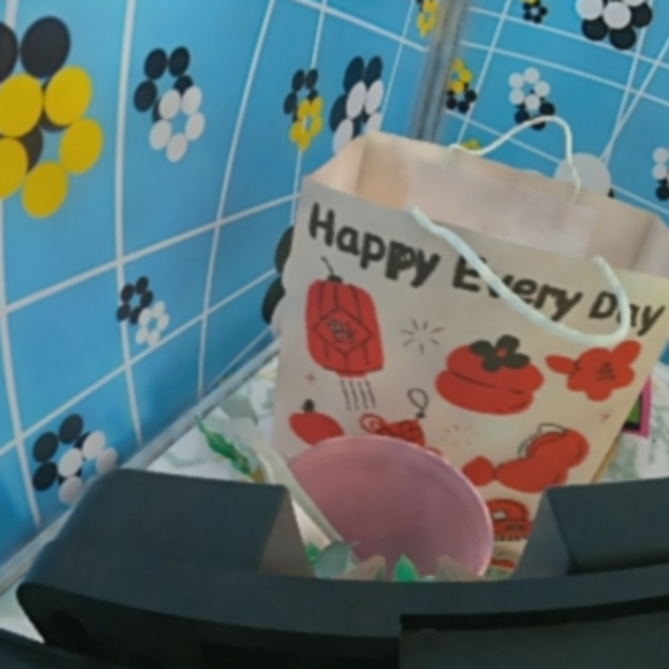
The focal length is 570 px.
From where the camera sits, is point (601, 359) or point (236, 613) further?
point (601, 359)

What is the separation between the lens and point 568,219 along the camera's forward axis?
354 mm

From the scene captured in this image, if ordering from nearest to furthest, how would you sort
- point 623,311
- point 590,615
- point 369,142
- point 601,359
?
point 590,615, point 623,311, point 601,359, point 369,142

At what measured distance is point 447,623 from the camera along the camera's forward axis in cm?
3.6

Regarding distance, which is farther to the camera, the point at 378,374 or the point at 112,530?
the point at 378,374

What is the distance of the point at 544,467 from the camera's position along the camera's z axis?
33.2 centimetres

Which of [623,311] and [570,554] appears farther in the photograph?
[623,311]

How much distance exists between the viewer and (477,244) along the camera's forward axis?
255 mm

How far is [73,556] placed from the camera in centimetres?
4.1

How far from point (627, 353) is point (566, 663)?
275 mm

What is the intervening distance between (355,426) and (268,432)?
6.16 inches

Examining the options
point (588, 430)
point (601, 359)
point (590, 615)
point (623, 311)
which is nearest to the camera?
point (590, 615)

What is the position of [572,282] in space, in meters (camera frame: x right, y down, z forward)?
(0.113, -0.023, 0.254)

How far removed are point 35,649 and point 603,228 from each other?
15.09 inches

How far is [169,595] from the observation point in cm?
3.8

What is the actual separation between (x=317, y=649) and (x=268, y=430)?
1.529 ft

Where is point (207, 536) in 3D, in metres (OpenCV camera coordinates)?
(-0.011, 0.017, 0.045)

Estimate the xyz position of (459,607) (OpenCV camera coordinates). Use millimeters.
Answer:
(8, 19, 36)

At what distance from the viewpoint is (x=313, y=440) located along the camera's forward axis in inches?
14.87

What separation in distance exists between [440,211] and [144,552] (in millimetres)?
364

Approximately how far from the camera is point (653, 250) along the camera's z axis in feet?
1.056

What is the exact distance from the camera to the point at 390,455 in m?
0.297

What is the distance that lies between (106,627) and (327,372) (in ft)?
0.986
